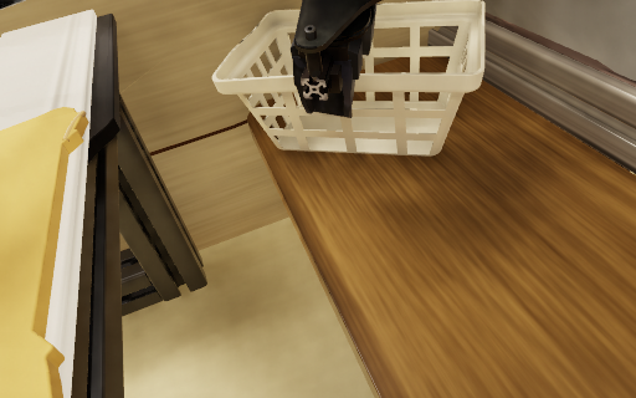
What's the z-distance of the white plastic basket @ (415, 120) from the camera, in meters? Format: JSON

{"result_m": 0.300}

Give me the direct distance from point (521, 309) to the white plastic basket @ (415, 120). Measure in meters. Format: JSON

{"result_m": 0.151}

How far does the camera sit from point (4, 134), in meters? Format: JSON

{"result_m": 0.155}

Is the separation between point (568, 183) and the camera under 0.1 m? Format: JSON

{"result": false}

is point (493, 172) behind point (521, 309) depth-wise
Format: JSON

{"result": true}

